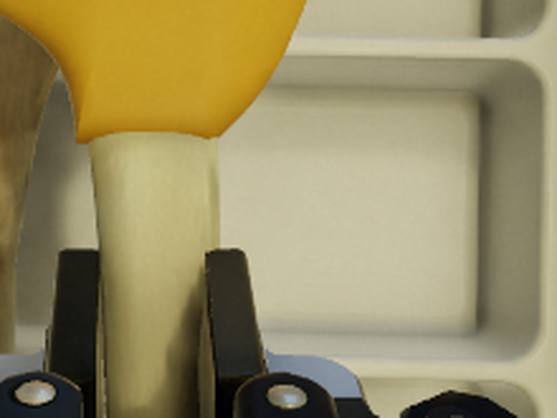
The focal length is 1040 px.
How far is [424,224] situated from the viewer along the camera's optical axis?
13.70 inches

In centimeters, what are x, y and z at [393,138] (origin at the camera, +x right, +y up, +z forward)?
(3.7, 2.3, 34.8)

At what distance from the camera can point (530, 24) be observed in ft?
1.039

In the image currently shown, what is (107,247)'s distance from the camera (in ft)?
0.519

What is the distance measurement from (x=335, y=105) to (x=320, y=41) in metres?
0.046

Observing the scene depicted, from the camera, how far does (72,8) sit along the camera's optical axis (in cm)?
16.1

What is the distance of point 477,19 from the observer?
35.1 centimetres

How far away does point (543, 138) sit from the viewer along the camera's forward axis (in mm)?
310

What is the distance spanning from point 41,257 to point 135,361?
0.607ft

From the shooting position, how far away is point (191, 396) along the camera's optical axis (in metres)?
0.157

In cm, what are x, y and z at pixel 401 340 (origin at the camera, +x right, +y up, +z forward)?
(3.8, -4.1, 33.1)

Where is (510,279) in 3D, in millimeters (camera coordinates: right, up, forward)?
(70, -22, 328)

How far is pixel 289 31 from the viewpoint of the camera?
0.556 feet

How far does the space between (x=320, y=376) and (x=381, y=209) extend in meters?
0.213

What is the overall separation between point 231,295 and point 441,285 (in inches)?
8.21

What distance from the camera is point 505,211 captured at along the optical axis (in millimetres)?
333
